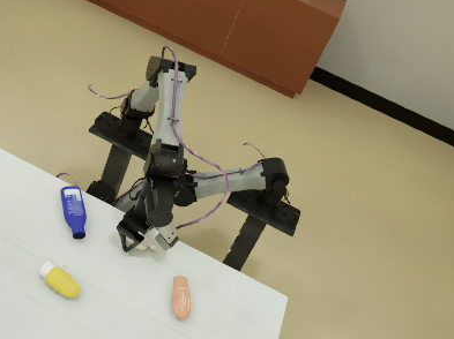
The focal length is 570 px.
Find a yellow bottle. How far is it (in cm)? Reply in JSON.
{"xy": [68, 284], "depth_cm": 119.3}
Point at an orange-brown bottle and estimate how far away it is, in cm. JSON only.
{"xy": [183, 313], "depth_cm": 123.6}
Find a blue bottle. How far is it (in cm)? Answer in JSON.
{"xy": [73, 217], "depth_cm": 134.8}
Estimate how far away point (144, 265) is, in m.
1.337
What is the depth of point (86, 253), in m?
1.311
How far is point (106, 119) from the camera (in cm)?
171.1
